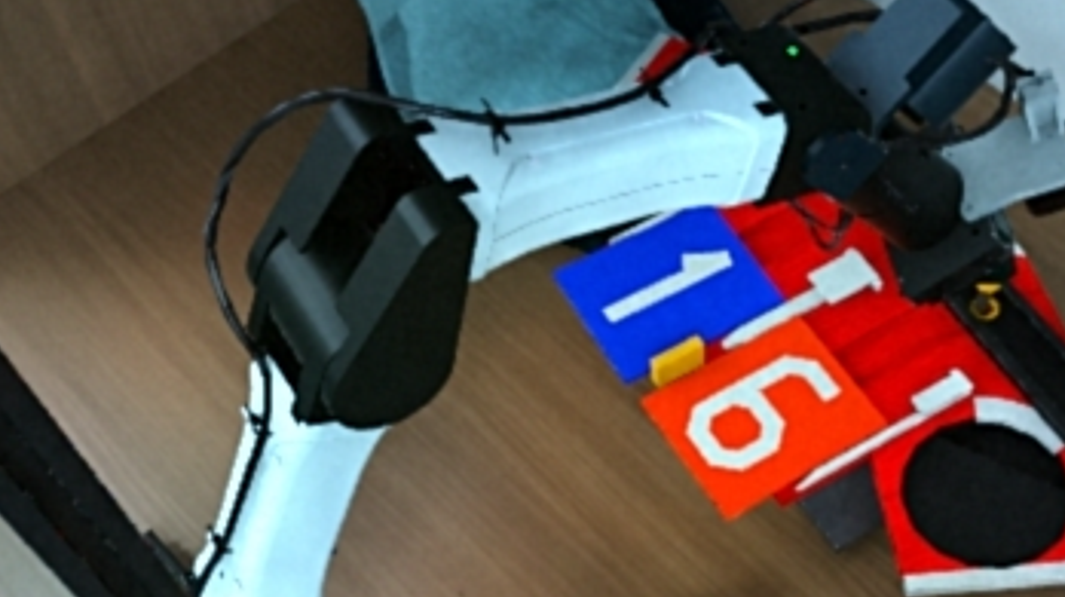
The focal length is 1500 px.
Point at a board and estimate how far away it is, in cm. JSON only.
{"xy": [999, 399], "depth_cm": 97.2}
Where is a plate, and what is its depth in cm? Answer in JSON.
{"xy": [803, 396], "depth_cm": 97.5}
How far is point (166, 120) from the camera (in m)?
1.279
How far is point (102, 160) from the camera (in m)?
1.262
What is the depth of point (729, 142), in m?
0.714
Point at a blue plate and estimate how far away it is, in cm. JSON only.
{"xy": [662, 292], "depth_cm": 101.9}
